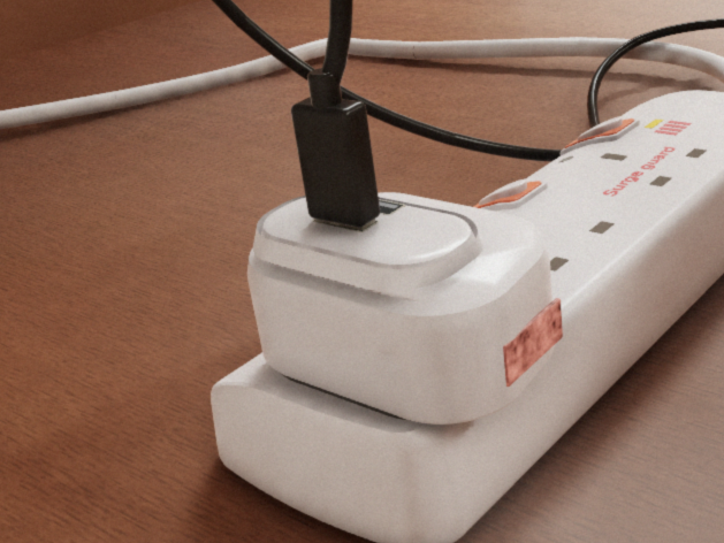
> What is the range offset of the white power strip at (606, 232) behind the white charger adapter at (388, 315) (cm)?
About 6.9 cm
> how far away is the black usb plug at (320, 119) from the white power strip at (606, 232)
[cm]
About 9.4 cm
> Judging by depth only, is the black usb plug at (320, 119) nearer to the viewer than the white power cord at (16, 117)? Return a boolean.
True
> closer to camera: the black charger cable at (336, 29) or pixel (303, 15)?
The black charger cable at (336, 29)
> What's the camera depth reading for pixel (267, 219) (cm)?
About 20.9 cm
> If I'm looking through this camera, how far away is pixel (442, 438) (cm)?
About 19.3 cm
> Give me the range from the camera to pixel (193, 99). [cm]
About 50.6 cm
